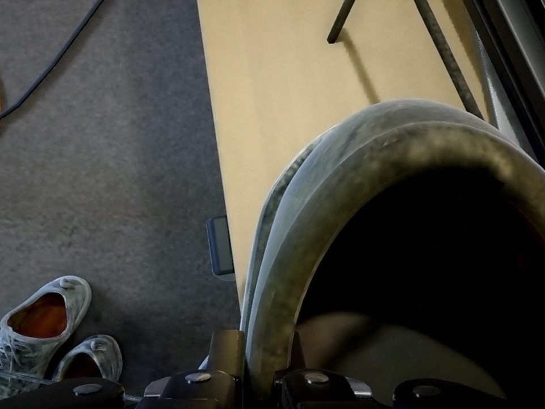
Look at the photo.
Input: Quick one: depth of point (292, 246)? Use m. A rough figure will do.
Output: 0.13
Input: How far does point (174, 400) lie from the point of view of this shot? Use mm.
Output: 99
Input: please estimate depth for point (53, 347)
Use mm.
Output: 1066
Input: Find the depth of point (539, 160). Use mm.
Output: 273
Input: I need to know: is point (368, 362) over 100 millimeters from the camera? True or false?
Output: true
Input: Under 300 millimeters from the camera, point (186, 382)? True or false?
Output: true
